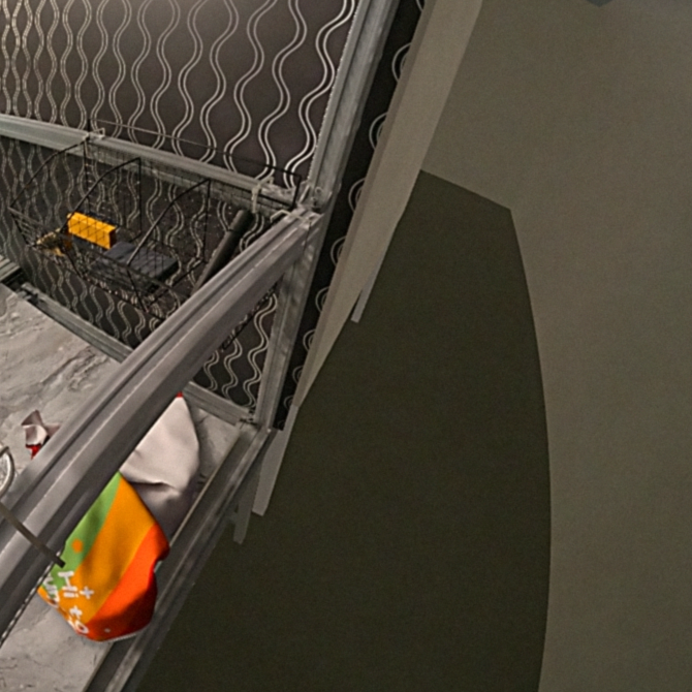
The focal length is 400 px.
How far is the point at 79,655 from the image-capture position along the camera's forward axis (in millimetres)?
315

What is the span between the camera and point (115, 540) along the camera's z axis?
0.382 m

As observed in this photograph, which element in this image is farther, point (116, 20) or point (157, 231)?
point (157, 231)

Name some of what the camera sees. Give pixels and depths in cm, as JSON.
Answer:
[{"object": "large black wire basket", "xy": [52, 230], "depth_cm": 34.4}]

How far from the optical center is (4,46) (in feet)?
1.187

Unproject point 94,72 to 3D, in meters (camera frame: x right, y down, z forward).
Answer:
(-0.353, -0.377, 0.382)

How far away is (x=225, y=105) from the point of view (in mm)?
389

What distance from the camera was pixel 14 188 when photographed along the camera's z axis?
1.860 feet

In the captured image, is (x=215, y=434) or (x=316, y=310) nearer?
(x=316, y=310)

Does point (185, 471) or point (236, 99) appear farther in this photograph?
point (185, 471)

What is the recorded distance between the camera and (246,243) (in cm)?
50.8

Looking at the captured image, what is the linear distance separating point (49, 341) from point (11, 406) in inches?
6.50

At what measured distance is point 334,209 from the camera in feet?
1.472

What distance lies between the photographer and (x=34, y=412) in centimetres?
47.2

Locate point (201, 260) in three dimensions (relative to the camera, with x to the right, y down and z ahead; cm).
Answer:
(-19.1, -11.2, 49.5)

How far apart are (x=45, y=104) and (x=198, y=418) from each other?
60.2 centimetres

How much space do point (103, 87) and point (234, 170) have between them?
9.82 inches

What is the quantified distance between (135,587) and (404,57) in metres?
0.640
